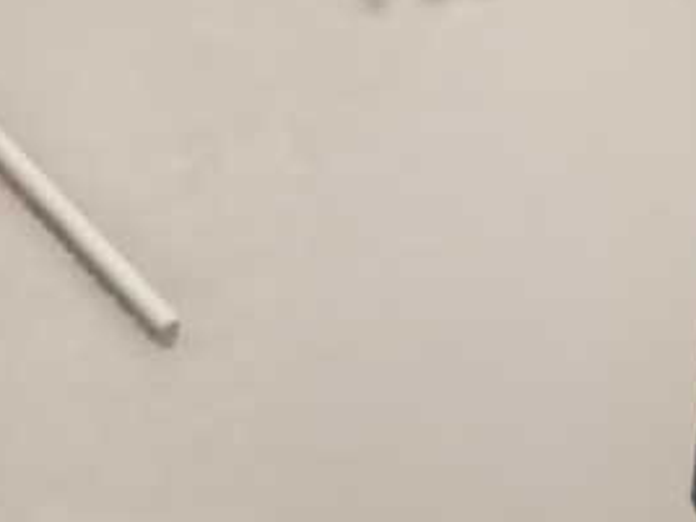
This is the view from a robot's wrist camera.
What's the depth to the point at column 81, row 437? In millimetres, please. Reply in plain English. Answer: Depth: 235 mm.
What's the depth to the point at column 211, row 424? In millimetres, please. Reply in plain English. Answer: Depth: 235 mm.
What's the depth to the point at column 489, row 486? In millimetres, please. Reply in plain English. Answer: Depth: 227 mm.
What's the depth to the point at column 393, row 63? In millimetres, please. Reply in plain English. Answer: Depth: 277 mm.
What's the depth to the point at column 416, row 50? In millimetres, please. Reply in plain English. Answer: Depth: 278 mm.
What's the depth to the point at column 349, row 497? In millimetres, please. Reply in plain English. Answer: Depth: 227 mm.
